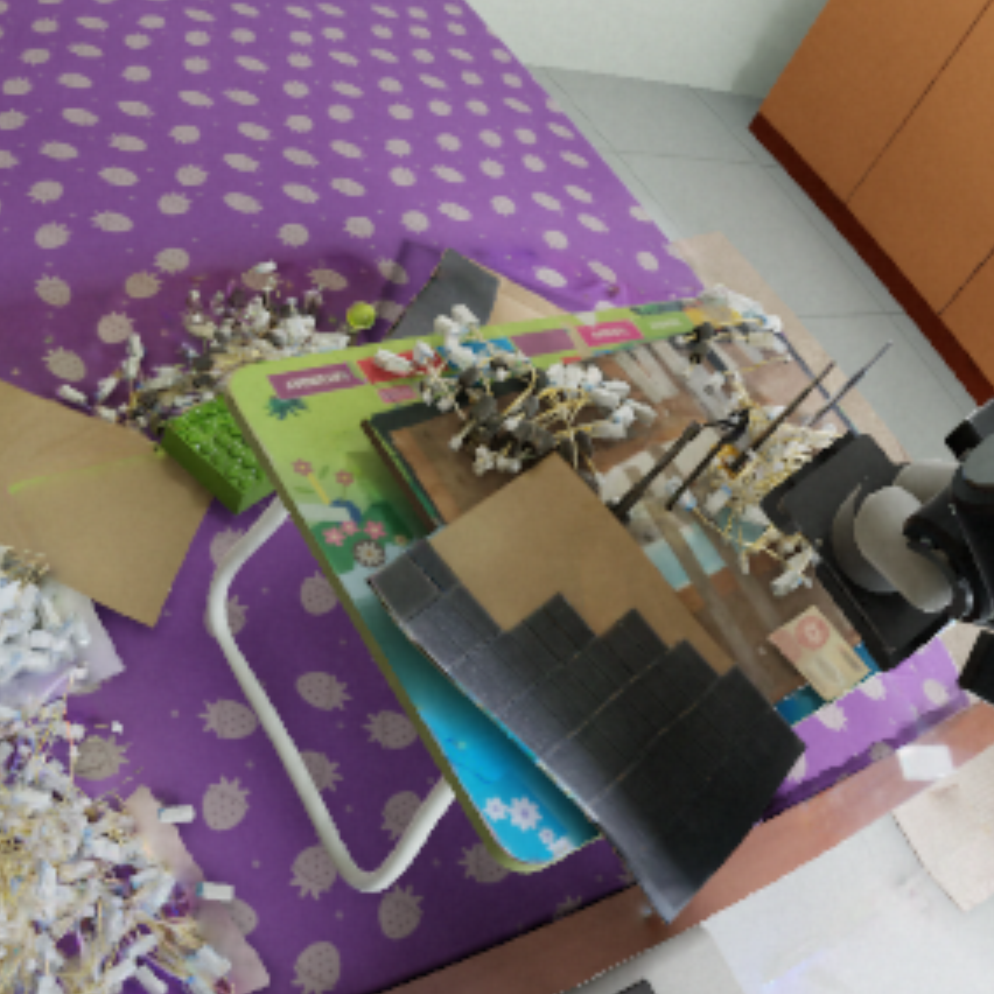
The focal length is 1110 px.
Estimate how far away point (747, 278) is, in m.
2.445
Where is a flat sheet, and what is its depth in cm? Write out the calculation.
Position in the image: (687, 757)
Edge pixels: (458, 516), (741, 840)
Span in pixels = sqrt((741 - 458)^2 + (840 - 516)^2) = 430 px
Physical span: about 26.8 cm
Distance from the camera = focal length * physical span / span in pixels = 1110 * 26.8 / 430 = 69.2 cm
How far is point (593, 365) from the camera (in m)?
0.831
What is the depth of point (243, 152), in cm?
135.1
